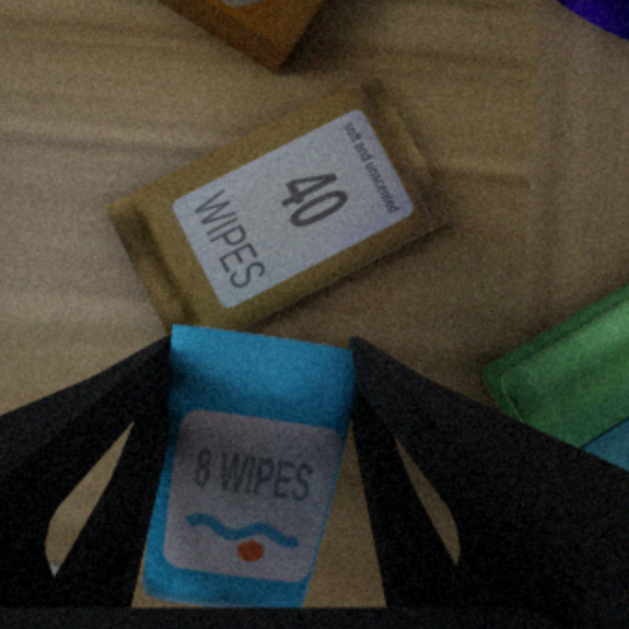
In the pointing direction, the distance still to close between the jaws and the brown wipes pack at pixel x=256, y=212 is 6.6 centimeters.
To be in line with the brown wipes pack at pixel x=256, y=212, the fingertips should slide 0.3 centimeters left.
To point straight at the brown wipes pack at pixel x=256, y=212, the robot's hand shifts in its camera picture up.
